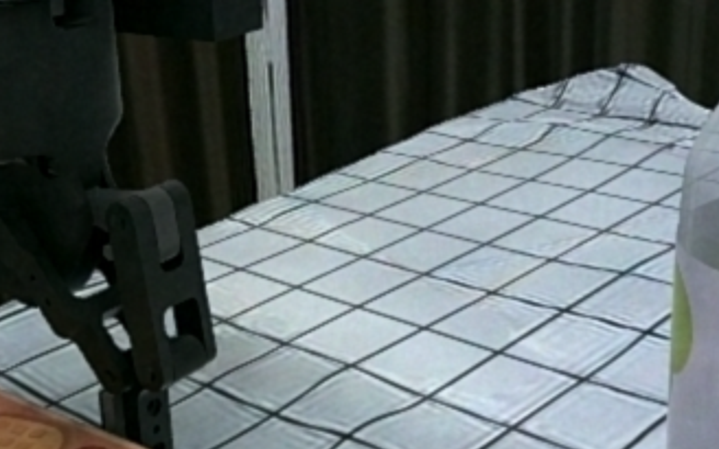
Give me the depth of the spot at pixel (x=268, y=327). In centimetres, please. No need to be exact. Don't use digits.

fifty-three centimetres

Give me the depth of the spot at pixel (x=518, y=305). In centimetres, please. No need to be exact. Don't use digits.

fifty-four centimetres

Give me the depth of the spot at pixel (x=590, y=27). In centimetres, please. No need to be exact. Don't use digits.

one hundred eight centimetres

